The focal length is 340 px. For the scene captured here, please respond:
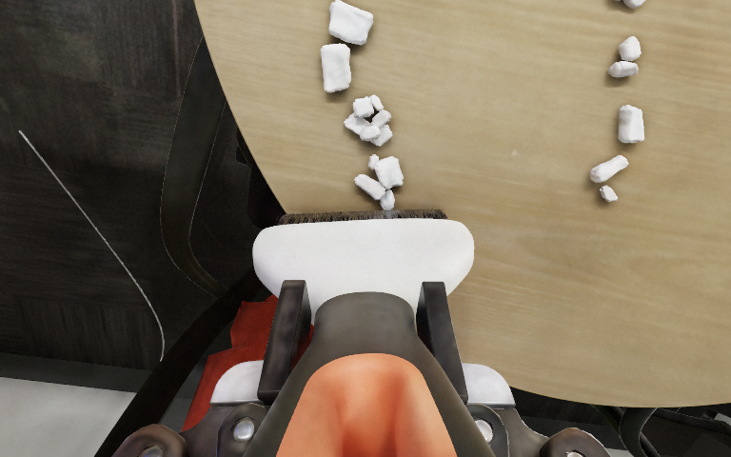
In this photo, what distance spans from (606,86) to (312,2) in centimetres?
23.0

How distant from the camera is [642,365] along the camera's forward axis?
376mm

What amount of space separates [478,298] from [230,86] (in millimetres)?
292

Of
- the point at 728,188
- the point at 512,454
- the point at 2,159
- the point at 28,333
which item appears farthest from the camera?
the point at 28,333

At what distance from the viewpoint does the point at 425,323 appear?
0.329 ft

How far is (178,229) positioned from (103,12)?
32.88 inches

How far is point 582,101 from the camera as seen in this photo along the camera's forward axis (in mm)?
268

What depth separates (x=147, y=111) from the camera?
0.97 meters

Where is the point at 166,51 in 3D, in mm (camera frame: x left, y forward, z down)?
(527, 908, -467)

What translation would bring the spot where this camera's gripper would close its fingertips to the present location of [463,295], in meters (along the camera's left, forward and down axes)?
(-0.098, 0.225, 0.044)

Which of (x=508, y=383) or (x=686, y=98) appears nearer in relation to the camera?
(x=686, y=98)

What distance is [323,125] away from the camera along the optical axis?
277 millimetres

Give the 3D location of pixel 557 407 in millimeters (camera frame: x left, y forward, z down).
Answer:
(-798, 1428, 746)

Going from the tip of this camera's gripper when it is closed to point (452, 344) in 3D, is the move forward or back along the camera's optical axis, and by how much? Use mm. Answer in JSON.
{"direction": "back", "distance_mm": 25}

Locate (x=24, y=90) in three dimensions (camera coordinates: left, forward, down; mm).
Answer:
(943, 949, -380)

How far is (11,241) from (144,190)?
51.6 centimetres

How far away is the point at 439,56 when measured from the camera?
0.26 meters

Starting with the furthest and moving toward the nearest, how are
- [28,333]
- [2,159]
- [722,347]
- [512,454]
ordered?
[28,333] > [2,159] > [722,347] > [512,454]

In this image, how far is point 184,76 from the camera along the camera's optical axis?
0.93m

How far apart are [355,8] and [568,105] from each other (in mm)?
179

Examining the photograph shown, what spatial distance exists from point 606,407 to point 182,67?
1.28 m

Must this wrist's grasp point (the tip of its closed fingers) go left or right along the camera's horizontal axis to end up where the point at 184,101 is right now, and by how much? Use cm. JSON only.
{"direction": "left", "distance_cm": 20.0}

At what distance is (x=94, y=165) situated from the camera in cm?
103.1

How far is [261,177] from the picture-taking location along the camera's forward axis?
0.54 m

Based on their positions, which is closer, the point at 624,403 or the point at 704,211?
the point at 704,211

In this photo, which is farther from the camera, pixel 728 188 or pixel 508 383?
pixel 508 383

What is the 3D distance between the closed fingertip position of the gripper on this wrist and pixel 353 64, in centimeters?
20.4
